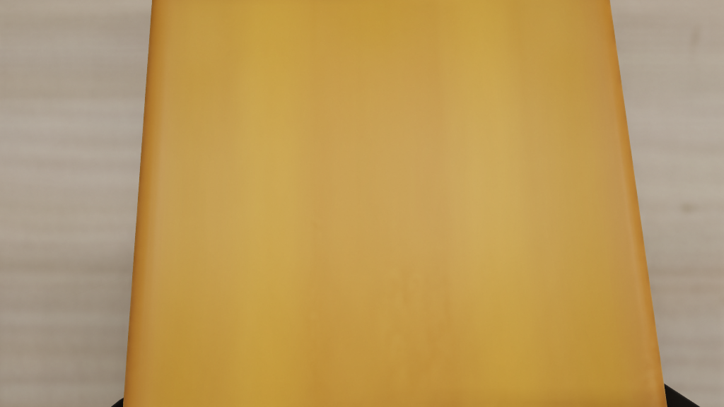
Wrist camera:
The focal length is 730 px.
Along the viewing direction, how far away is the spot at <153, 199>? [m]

0.100 m, roughly.

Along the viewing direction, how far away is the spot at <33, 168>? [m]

0.209 m, roughly.

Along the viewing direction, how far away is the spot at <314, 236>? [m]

0.098 m, roughly.

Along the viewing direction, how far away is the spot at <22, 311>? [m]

0.198 m, roughly.

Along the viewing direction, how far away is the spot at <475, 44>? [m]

0.105 m, roughly.

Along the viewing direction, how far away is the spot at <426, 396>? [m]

0.091 m, roughly.

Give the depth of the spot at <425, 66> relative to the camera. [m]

Maybe 0.104 m.

